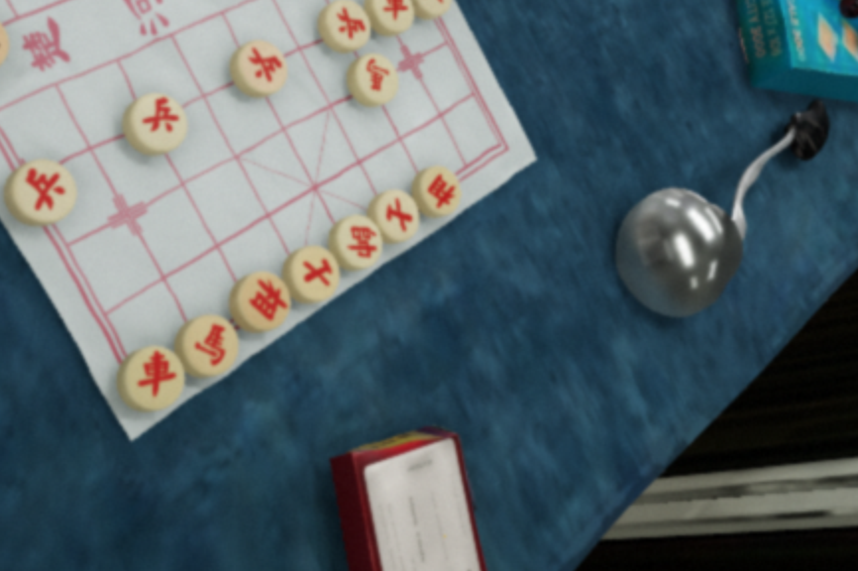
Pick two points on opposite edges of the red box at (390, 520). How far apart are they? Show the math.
True span: about 6.2 cm
Edge pixels: (342, 529), (475, 506)
Span in the image = sqrt((475 - 342)^2 + (529 - 506)^2) = 135 px
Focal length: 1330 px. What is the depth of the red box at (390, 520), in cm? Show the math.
Depth = focal length * true span / span in the image = 1330 * 6.2 / 135 = 61.1 cm
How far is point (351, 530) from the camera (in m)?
0.57
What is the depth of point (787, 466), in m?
0.78
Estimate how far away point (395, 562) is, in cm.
56.8
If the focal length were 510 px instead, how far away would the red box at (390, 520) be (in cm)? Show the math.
Depth = focal length * true span / span in the image = 510 * 6.2 / 135 = 23.4 cm
